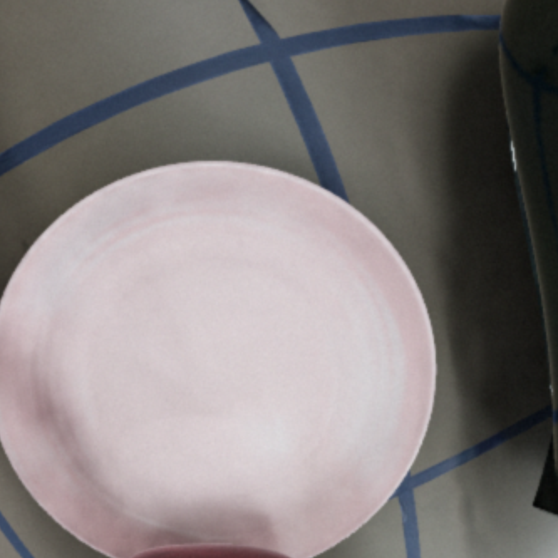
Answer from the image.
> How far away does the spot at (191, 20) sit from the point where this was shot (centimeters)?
16.1
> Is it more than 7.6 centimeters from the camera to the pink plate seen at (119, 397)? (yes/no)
Yes.
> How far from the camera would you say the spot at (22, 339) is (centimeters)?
14.8
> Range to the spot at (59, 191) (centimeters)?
16.1
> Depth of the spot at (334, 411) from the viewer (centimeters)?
18.9
